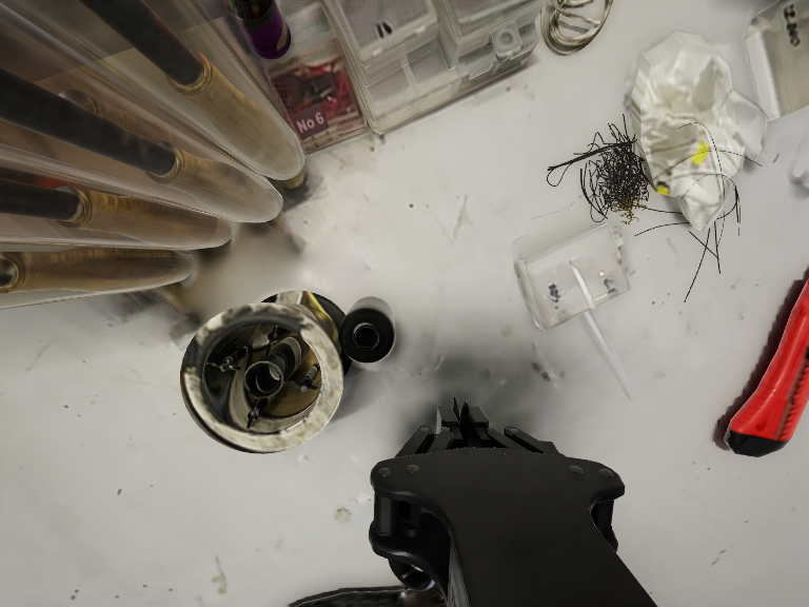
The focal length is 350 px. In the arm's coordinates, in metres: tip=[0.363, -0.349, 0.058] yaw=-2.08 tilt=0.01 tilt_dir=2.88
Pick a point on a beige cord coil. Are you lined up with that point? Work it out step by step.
Beige cord coil: at (586, 39)
Spot straight below the gripper: (442, 387)
Offset right in the picture ≈ 0.075 m
Offset up in the picture ≈ 0.223 m
Picture right, in the arm's axes = (cos(yaw), sin(yaw)) = (cos(-2.08), sin(-2.08)) = (-0.487, -0.873)
Picture up, in the arm's axes = (-sin(yaw), cos(yaw)) = (0.873, -0.487)
Move = offset right · picture right + offset up · picture up = 0.075 · (-0.487, -0.873) + 0.223 · (0.873, -0.487) = (0.158, -0.174) m
Target = tip + move = (0.363, -0.349) + (0.158, -0.174) = (0.521, -0.523) m
Length of the move = √(0.158² + (-0.174)²) = 0.235 m
Lined up (within 0.02 m)? 0.235 ≥ 0.02, so no
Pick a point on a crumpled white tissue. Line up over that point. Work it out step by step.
Crumpled white tissue: at (664, 91)
Spot straight below the gripper: (442, 387)
Offset right in the picture ≈ 0.118 m
Offset up in the picture ≈ 0.191 m
Picture right, in the arm's axes = (cos(yaw), sin(yaw)) = (cos(-2.08), sin(-2.08)) = (-0.487, -0.873)
Picture up, in the arm's axes = (-sin(yaw), cos(yaw)) = (0.873, -0.487)
Move = offset right · picture right + offset up · picture up = 0.118 · (-0.487, -0.873) + 0.191 · (0.873, -0.487) = (0.109, -0.196) m
Target = tip + move = (0.363, -0.349) + (0.109, -0.196) = (0.472, -0.545) m
Length of the move = √(0.109² + (-0.196)²) = 0.224 m
Lined up before the move (within 0.02 m)? 0.224 ≥ 0.02, so no
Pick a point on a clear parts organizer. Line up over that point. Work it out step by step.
Clear parts organizer: at (414, 92)
Spot straight below the gripper: (442, 387)
Offset right in the picture ≈ -0.029 m
Offset up in the picture ≈ 0.179 m
Picture right, in the arm's axes = (cos(yaw), sin(yaw)) = (cos(-2.08), sin(-2.08)) = (-0.487, -0.873)
Picture up, in the arm's axes = (-sin(yaw), cos(yaw)) = (0.873, -0.487)
Move = offset right · picture right + offset up · picture up = -0.029 · (-0.487, -0.873) + 0.179 · (0.873, -0.487) = (0.170, -0.062) m
Target = tip + move = (0.363, -0.349) + (0.170, -0.062) = (0.533, -0.411) m
Length of the move = √(0.170² + (-0.062)²) = 0.181 m
Lined up before the move (within 0.02 m)? 0.181 ≥ 0.02, so no
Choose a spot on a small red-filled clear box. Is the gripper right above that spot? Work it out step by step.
Small red-filled clear box: at (319, 73)
Spot straight below the gripper: (442, 387)
Offset right in the picture ≈ -0.082 m
Offset up in the picture ≈ 0.189 m
Picture right, in the arm's axes = (cos(yaw), sin(yaw)) = (cos(-2.08), sin(-2.08)) = (-0.487, -0.873)
Picture up, in the arm's axes = (-sin(yaw), cos(yaw)) = (0.873, -0.487)
Move = offset right · picture right + offset up · picture up = -0.082 · (-0.487, -0.873) + 0.189 · (0.873, -0.487) = (0.205, -0.020) m
Target = tip + move = (0.363, -0.349) + (0.205, -0.020) = (0.568, -0.369) m
Length of the move = √(0.205² + (-0.020)²) = 0.206 m
Lined up (within 0.02 m)? 0.206 ≥ 0.02, so no
